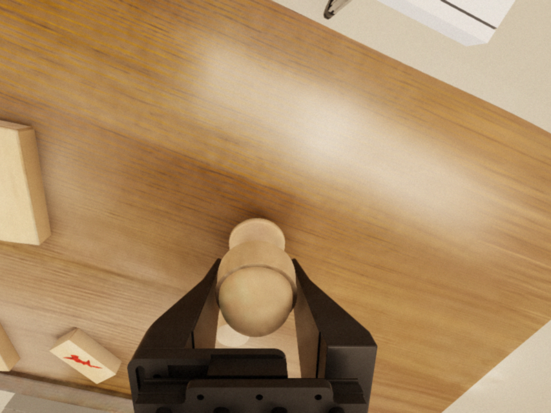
the point at (31, 203) → the long light wooden block at (10, 144) length = 43 millimeters
the point at (480, 321) depth value = 283 millimeters
direct distance the point at (480, 321)–the point at (478, 275) = 62 millimeters
nearer item, the point at (478, 275) vs the point at (207, 225) = the point at (207, 225)
measured distance the point at (336, 299) to the point at (65, 262) = 247 millimeters
